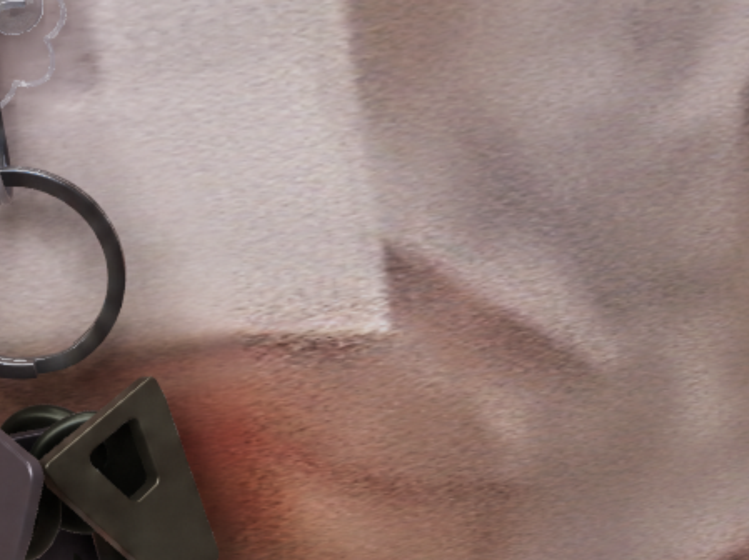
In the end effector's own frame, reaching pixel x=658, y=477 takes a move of 63 millimeters right, 33 millimeters down and 87 millimeters forward.
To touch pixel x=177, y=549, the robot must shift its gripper 15 millimeters left, 34 millimeters down and 64 millimeters forward.
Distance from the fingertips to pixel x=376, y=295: 83 millimeters.
